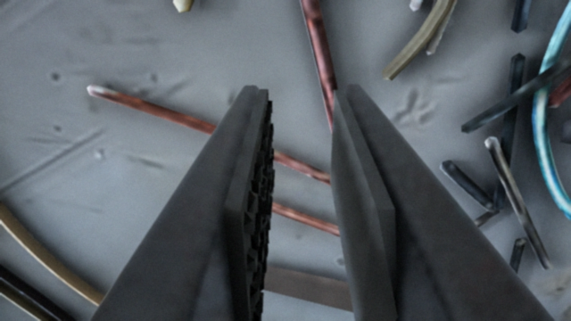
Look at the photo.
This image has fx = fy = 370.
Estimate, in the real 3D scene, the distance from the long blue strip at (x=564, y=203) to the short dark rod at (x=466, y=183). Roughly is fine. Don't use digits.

four centimetres

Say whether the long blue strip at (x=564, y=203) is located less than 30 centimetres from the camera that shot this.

yep

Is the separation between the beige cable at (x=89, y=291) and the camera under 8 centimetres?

nope

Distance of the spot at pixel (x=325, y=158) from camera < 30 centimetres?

yep

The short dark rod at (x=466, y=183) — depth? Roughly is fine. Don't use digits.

fifteen centimetres

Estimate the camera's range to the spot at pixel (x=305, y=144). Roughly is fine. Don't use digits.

fourteen centimetres

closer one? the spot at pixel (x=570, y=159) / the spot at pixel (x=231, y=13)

the spot at pixel (x=231, y=13)

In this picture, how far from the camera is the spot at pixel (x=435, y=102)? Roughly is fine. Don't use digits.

fourteen centimetres

